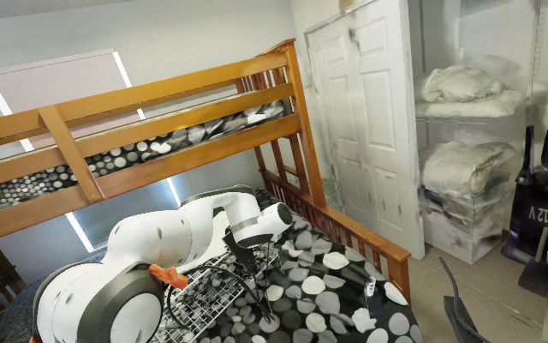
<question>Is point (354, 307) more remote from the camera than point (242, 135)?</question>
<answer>No.</answer>
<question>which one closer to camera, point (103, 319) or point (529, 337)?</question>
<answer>point (103, 319)</answer>
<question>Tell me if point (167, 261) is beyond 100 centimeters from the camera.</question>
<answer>No.</answer>
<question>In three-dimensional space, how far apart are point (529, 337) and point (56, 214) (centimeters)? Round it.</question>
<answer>249</answer>
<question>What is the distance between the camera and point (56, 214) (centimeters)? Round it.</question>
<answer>100</answer>
